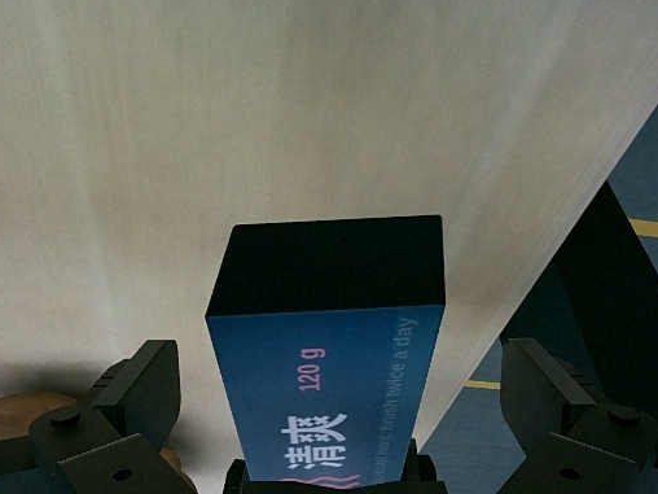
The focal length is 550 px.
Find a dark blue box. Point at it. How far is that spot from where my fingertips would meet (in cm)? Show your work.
Where the fingertips would meet: at (339, 363), depth ≈ 15.1 cm
Dark blue box: at (306, 301), depth ≈ 12.0 cm
Ahead = object depth - fingertip depth = 12.0 - 15.1 = -3.1 cm
Right of the fingertips ≈ -0.8 cm
Down from the fingertips ≈ -2.1 cm
Straight-line distance = √(ahead² + right² + down²) = √((-3.1)² + (-0.8)² + (-2.1)²) = 3.8 cm
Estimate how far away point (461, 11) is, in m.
0.200
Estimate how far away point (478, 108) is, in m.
0.229
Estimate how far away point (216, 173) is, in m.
0.255
